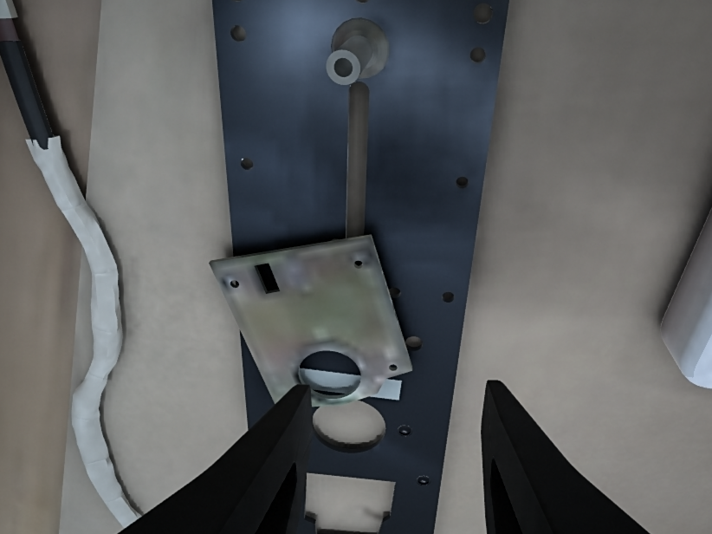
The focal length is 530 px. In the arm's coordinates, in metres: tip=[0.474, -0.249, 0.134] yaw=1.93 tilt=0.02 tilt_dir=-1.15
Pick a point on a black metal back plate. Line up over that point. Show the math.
Black metal back plate: pixel (305, 148)
Going straight down, the gripper lands at: (410, 266)
Gap right in the picture ≈ -0.030 m
Gap up in the picture ≈ 0.036 m
Picture right, in the arm's axes = (cos(yaw), sin(yaw)) = (cos(1.93), sin(1.93)) = (-0.352, 0.936)
Picture up, in the arm's axes = (-sin(yaw), cos(yaw)) = (-0.936, -0.352)
Move = gap right × picture right + gap up × picture up = -0.030 × (-0.352, 0.936) + 0.036 × (-0.936, -0.352) = (-0.023, -0.041) m
Target = tip + move = (0.474, -0.249) + (-0.023, -0.041) = (0.451, -0.290) m
Distance to move = √((-0.023)² + (-0.041)²) = 0.047 m
Lined up already (within 0.02 m)? 0.047 ≥ 0.02, so no
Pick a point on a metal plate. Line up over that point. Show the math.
Metal plate: pixel (317, 320)
Going straight down, the gripper lands at: (410, 266)
Gap right in the picture ≈ -0.028 m
Gap up in the picture ≈ -0.018 m
Picture right, in the arm's axes = (cos(yaw), sin(yaw)) = (cos(1.93), sin(1.93)) = (-0.352, 0.936)
Picture up, in the arm's axes = (-sin(yaw), cos(yaw)) = (-0.936, -0.352)
Move = gap right × picture right + gap up × picture up = -0.028 × (-0.352, 0.936) + (-0.018) × (-0.936, -0.352) = (0.027, -0.020) m
Target = tip + move = (0.474, -0.249) + (0.027, -0.020) = (0.501, -0.269) m
Distance to move = √(0.027² + (-0.020)²) = 0.034 m
Lined up already (within 0.02 m)? 0.034 ≥ 0.02, so no
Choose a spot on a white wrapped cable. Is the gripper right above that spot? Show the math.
White wrapped cable: pixel (96, 452)
Going straight down, the gripper lands at: (410, 266)
Gap right in the picture ≈ -0.117 m
Gap up in the picture ≈ -0.089 m
Picture right, in the arm's axes = (cos(yaw), sin(yaw)) = (cos(1.93), sin(1.93)) = (-0.352, 0.936)
Picture up, in the arm's axes = (-sin(yaw), cos(yaw)) = (-0.936, -0.352)
Move = gap right × picture right + gap up × picture up = -0.117 × (-0.352, 0.936) + (-0.089) × (-0.936, -0.352) = (0.124, -0.078) m
Target = tip + move = (0.474, -0.249) + (0.124, -0.078) = (0.598, -0.327) m
Distance to move = √(0.124² + (-0.078)²) = 0.146 m
Lined up (within 0.02 m)? 0.146 ≥ 0.02, so no
